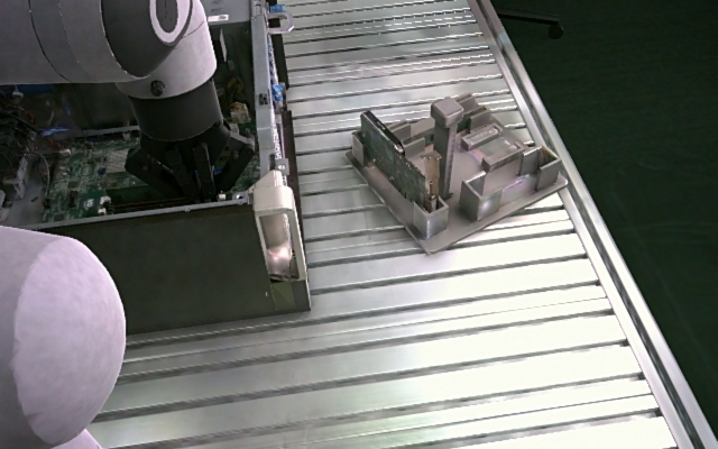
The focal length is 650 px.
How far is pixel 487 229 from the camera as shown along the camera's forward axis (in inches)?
31.86

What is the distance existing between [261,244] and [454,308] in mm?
230

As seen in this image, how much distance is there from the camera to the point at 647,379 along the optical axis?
2.181ft

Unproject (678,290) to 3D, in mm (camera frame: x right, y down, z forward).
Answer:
(846, 174, 1733)

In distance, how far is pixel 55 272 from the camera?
0.908 ft

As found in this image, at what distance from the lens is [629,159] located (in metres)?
2.068

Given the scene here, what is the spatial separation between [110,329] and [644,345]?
59.3 centimetres

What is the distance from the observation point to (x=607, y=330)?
0.705 metres

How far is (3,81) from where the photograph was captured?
17.53 inches

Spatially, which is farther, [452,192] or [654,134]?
[654,134]

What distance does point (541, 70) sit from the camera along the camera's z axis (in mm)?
2400

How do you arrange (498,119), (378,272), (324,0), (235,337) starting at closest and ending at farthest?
1. (235,337)
2. (378,272)
3. (498,119)
4. (324,0)

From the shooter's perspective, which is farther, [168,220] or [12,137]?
[12,137]

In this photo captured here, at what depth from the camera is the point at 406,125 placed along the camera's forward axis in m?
0.897

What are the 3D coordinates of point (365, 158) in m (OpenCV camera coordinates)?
(0.008, -0.087, 0.871)

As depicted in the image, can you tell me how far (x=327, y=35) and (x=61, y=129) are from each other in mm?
455

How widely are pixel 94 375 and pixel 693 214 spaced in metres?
1.955

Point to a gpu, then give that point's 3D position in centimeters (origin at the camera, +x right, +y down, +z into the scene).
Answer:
(425, 191), at (7.7, -3.8, 75.3)
